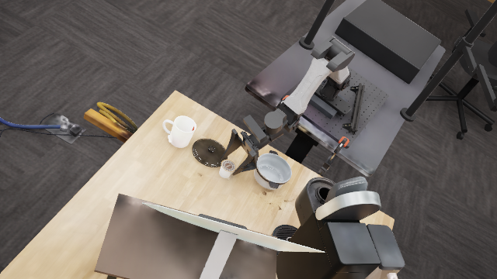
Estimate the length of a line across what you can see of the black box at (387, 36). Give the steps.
Physical size ~ 40.7 cm
Edge pixels: (351, 11), (425, 62)
Apparent size = sqrt((425 - 351)**2 + (62 - 11)**2) = 90 px
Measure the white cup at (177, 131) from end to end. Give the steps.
Physical size ~ 10.2 cm
Edge pixels: (167, 136), (195, 124)
Apparent size = sqrt((195 - 167)**2 + (136 - 124)**2) = 30 px
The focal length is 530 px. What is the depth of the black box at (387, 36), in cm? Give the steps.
Depth = focal length * physical size / apparent size = 530 * 40.7 / 90 = 239.7 cm
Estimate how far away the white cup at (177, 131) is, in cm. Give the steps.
Depth = focal length * physical size / apparent size = 530 * 10.2 / 30 = 180.2 cm
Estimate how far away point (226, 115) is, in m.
2.990
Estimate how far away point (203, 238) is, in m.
1.288
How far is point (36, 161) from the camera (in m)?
2.339
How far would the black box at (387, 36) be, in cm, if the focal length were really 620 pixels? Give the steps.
Depth = focal length * physical size / apparent size = 620 * 40.7 / 90 = 280.4 cm
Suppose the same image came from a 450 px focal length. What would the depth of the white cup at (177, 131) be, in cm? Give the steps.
Depth = focal length * physical size / apparent size = 450 * 10.2 / 30 = 153.0 cm
